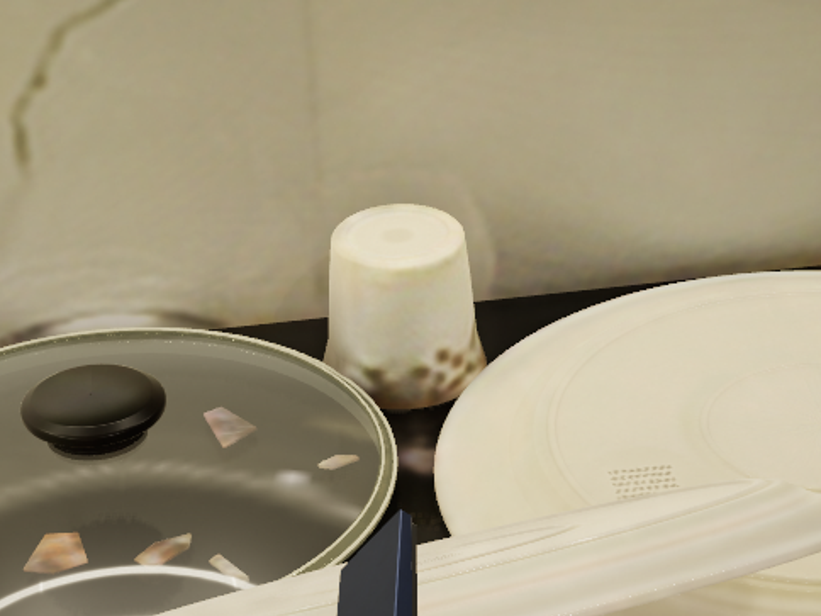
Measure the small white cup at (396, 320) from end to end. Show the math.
True size: about 8.8 cm
Edges: (377, 207), (412, 408)
Apparent size = sqrt((412 - 377)^2 + (408 - 207)^2) = 204 px
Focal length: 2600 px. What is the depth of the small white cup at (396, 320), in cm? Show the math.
Distance from the camera = focal length * true size / apparent size = 2600 * 8.8 / 204 = 112.2 cm
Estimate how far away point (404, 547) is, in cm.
66.3
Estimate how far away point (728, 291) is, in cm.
113.8
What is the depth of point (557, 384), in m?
1.065
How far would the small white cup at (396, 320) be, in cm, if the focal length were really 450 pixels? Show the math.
Distance from the camera = focal length * true size / apparent size = 450 * 8.8 / 204 = 19.4 cm
